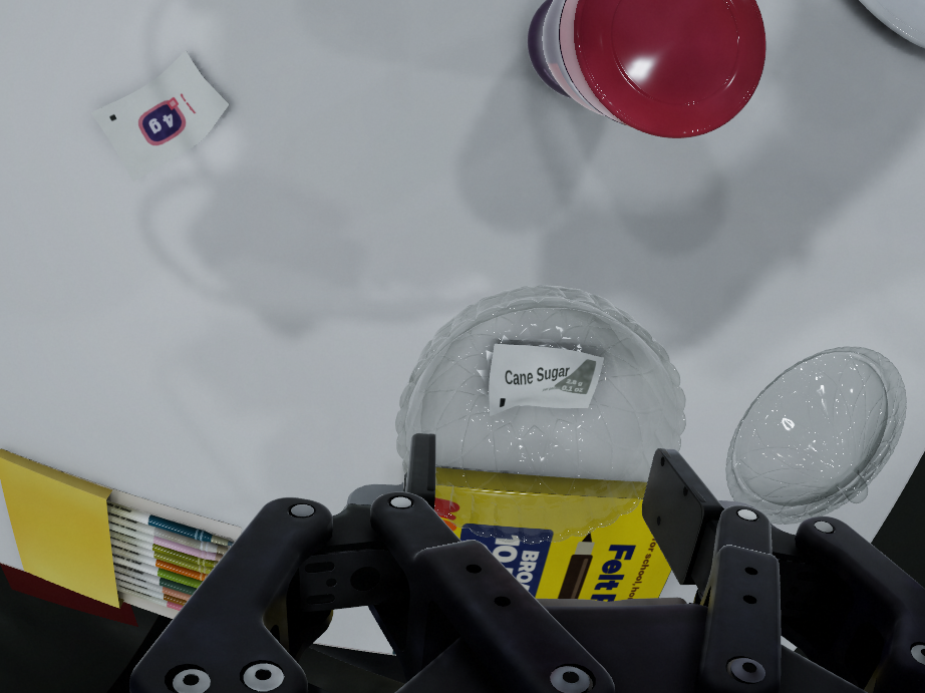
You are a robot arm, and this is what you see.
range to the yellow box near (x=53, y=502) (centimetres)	36
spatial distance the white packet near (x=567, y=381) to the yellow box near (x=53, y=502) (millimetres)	339
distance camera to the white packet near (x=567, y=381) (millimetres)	293
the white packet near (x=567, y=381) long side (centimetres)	5
